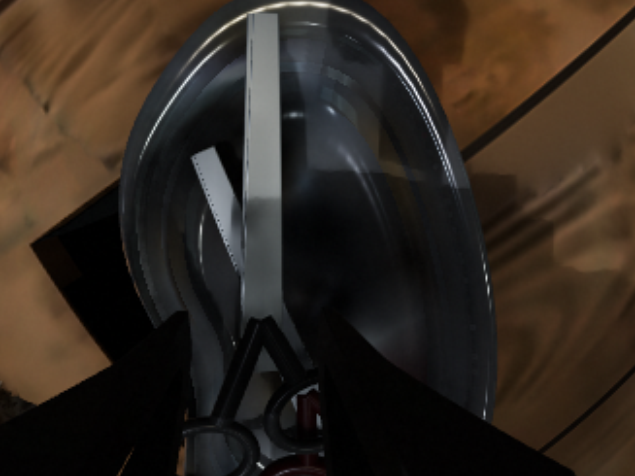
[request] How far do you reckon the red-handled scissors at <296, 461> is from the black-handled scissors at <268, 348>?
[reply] 5.8 cm
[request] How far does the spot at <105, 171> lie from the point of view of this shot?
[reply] 16.6 cm
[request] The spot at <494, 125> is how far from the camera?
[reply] 17.9 cm
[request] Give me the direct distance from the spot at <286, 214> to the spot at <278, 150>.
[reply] 4.3 cm
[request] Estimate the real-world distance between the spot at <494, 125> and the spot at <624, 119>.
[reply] 7.8 cm
